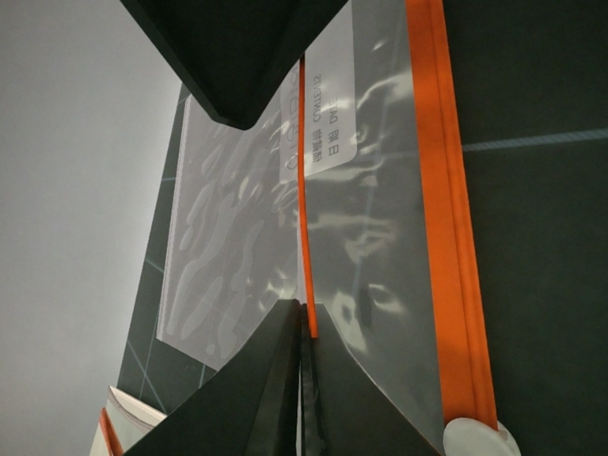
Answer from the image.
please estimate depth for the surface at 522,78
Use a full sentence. The camera is separated from the surface at 522,78 by 7.6 cm.
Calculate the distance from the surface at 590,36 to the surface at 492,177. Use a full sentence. The surface at 590,36 and the surface at 492,177 sit about 4.5 cm from each other.
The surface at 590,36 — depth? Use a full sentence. The depth of the surface at 590,36 is 6.7 cm.
